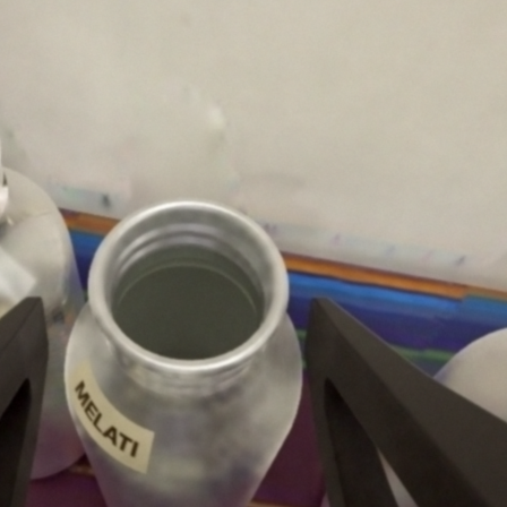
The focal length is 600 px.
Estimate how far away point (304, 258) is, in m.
0.281
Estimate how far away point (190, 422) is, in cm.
11.2
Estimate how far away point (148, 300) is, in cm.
16.1
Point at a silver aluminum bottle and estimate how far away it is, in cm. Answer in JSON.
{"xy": [196, 406], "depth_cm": 11.1}
